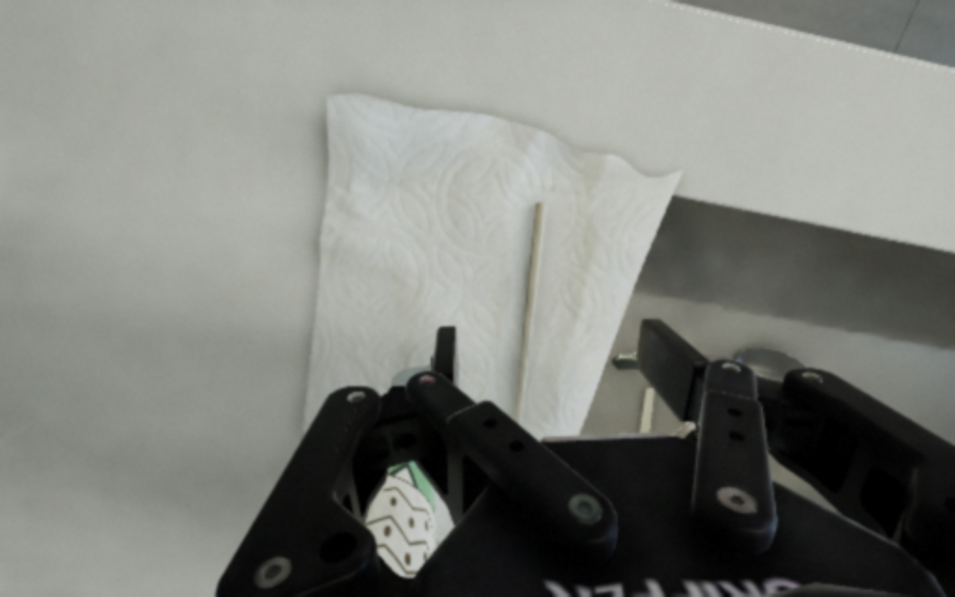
Closer to the jaws, the wooden chopstick or is it point (232, 222)?
Answer: The wooden chopstick — that one's closer.
Are the gripper fingertips closer than 20 centimetres to point (873, 258)? (yes/no)
Answer: no
Going 4 centimetres along the direction the fingers point: short of point (705, 198) still? (yes/no)
Answer: yes
can u tell if point (705, 198) is left or right of gripper
Answer: Pretty sure it's right.
How much up-down offset separates point (705, 198) from the TCP's approach line in the tool frame? A rough figure will do.
Answer: Nudge it 5 centimetres up.
